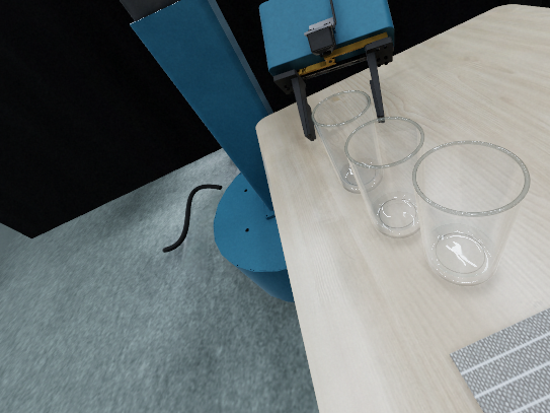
Would you say the spot at [76, 120] is behind the spot at [4, 18], depth-wise, from the camera's view? Yes or no?
Answer: yes
So how far away from us is the spot at [286, 196] in this picture? Reply in plain English.
Answer: About 14.4 in from the camera.
Quick sanity check: the spot at [529, 209] more than 4 in out from the camera? Yes or no?
Answer: yes
Could you check if the spot at [323, 229] is closer to the camera than 19 in? Yes or no?
Answer: yes
In terms of depth, which comes first from the camera: the spot at [547, 5] or the spot at [298, 227]? Reply in plain English.
Answer: The spot at [298, 227] is nearer the lens.
